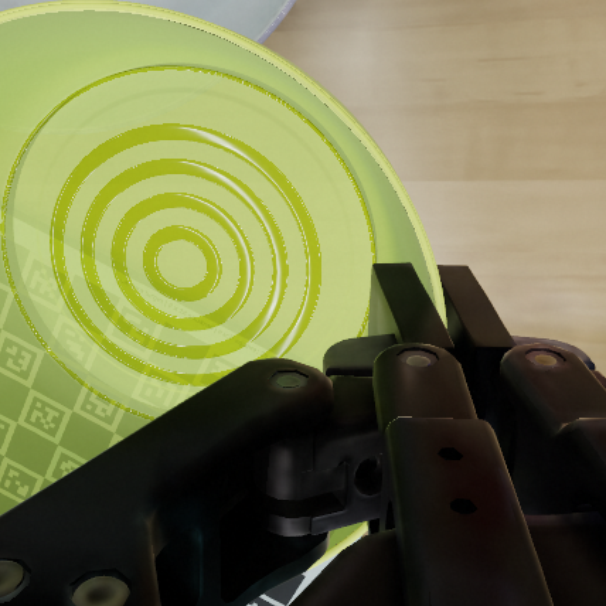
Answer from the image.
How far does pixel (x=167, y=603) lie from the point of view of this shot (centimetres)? about 11.1 centimetres
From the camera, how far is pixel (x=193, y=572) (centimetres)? about 10.9 centimetres
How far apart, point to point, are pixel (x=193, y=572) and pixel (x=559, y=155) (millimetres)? about 238 millimetres
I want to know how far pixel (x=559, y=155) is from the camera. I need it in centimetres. about 31.0 centimetres
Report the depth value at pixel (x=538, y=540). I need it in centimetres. about 9.7 centimetres
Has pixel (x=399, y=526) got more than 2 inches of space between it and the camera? yes
